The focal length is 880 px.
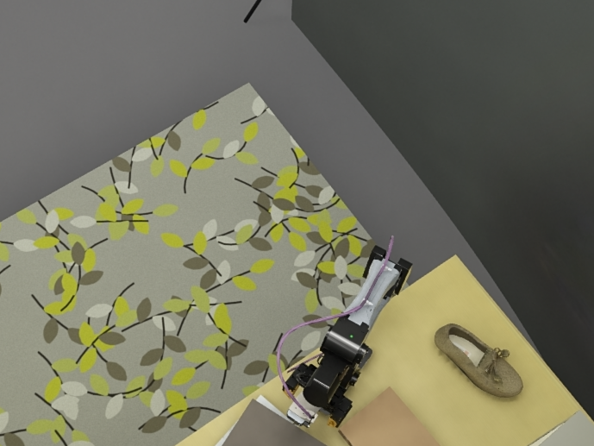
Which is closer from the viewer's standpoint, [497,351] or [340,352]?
[340,352]

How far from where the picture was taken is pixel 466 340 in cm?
217.3

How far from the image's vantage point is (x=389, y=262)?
187.7 cm

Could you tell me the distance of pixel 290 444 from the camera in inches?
79.12

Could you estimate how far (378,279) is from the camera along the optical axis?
6.056ft

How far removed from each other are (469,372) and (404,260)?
1.352 ft

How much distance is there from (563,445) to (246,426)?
993mm

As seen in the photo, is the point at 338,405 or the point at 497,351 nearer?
the point at 338,405

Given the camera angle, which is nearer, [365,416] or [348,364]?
[348,364]

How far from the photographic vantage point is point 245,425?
2025mm

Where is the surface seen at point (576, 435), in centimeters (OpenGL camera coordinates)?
(37.7, -28.7, -117.4)

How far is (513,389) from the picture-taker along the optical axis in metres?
2.103

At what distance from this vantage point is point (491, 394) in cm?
212.7

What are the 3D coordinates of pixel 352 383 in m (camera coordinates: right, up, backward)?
(0.127, -0.370, -2.021)

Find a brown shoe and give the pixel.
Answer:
[483, 355]

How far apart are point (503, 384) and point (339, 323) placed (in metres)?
0.564

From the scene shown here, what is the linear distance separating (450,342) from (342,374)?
420mm

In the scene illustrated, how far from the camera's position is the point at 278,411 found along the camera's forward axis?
2084mm

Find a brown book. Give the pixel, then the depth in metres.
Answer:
(407, 442), 2.057 metres
